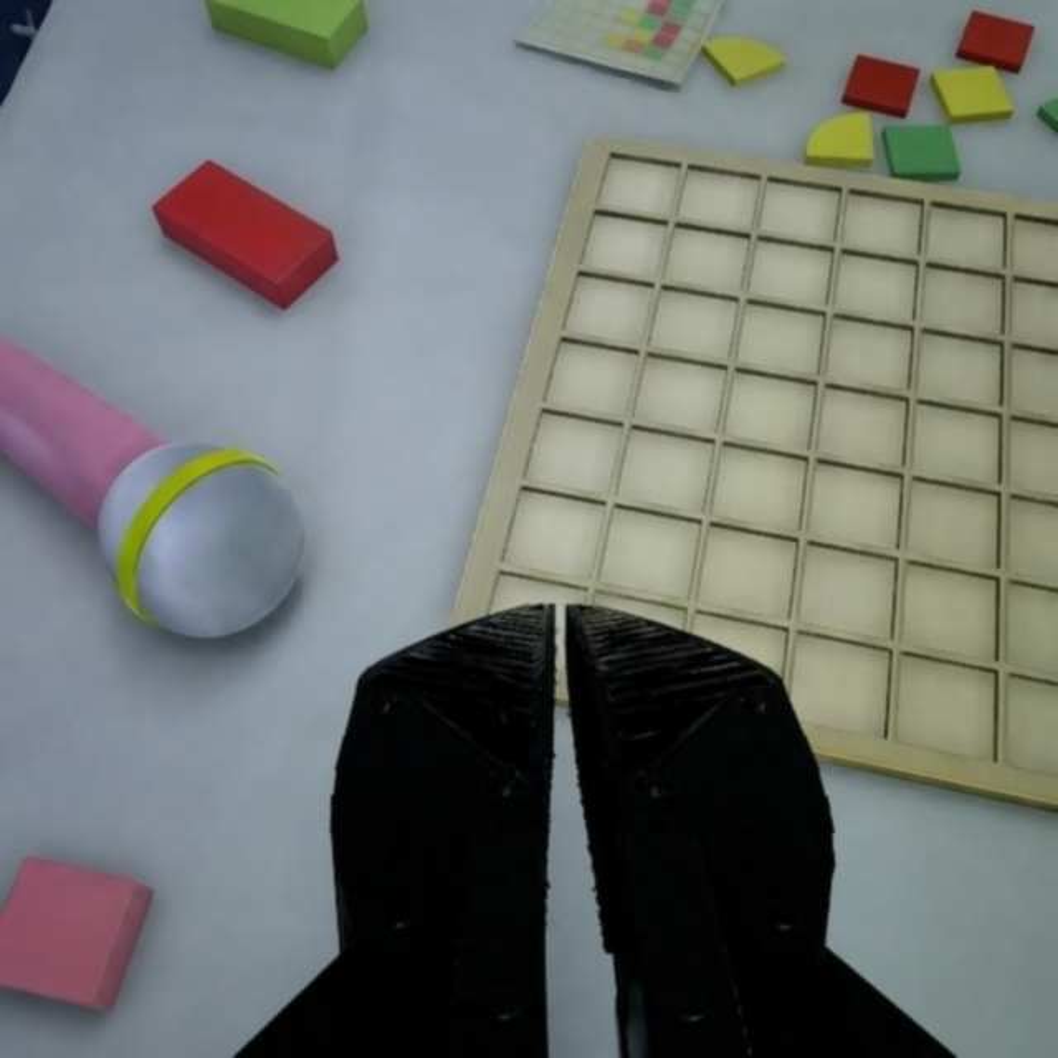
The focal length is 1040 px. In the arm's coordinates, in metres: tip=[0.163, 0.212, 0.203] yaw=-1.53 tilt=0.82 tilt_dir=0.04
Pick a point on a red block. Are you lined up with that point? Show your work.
Red block: pixel (271, 253)
Spot straight below the gripper: (552, 769)
Error right in the image ≈ -0.093 m
Error up in the image ≈ 0.172 m
Image right, in the arm's axes = (cos(yaw), sin(yaw)) = (cos(-1.53), sin(-1.53)) = (0.041, -0.999)
Image up, in the arm's axes = (-sin(yaw), cos(yaw)) = (0.999, 0.041)
Move = error right × image right + error up × image up = -0.093 × (0.041, -0.999) + 0.172 × (0.999, 0.041) = (0.168, 0.100) m
Goal = tip + move = (0.163, 0.212) + (0.168, 0.100) = (0.331, 0.312) m
Length of the move = √(0.168² + 0.100²) = 0.196 m
Lined up (within 0.02 m)? 0.196 ≥ 0.02, so no
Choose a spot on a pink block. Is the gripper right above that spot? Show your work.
Pink block: pixel (90, 918)
Spot straight below the gripper: (552, 769)
Error right in the image ≈ -0.114 m
Error up in the image ≈ -0.040 m
Image right, in the arm's axes = (cos(yaw), sin(yaw)) = (cos(-1.53), sin(-1.53)) = (0.041, -0.999)
Image up, in the arm's axes = (-sin(yaw), cos(yaw)) = (0.999, 0.041)
Move = error right × image right + error up × image up = -0.114 × (0.041, -0.999) + (-0.040) × (0.999, 0.041) = (-0.045, 0.112) m
Goal = tip + move = (0.163, 0.212) + (-0.045, 0.112) = (0.118, 0.324) m
Length of the move = √((-0.045)² + 0.112²) = 0.121 m
Lined up (within 0.02 m)? 0.121 ≥ 0.02, so no
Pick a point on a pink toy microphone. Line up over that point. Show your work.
Pink toy microphone: pixel (212, 543)
Spot straight below the gripper: (552, 769)
Error right in the image ≈ -0.086 m
Error up in the image ≈ 0.045 m
Image right, in the arm's axes = (cos(yaw), sin(yaw)) = (cos(-1.53), sin(-1.53)) = (0.041, -0.999)
Image up, in the arm's axes = (-sin(yaw), cos(yaw)) = (0.999, 0.041)
Move = error right × image right + error up × image up = -0.086 × (0.041, -0.999) + 0.045 × (0.999, 0.041) = (0.041, 0.088) m
Goal = tip + move = (0.163, 0.212) + (0.041, 0.088) = (0.204, 0.300) m
Length of the move = √(0.041² + 0.088²) = 0.097 m
Lined up already (within 0.02 m)? 0.097 ≥ 0.02, so no
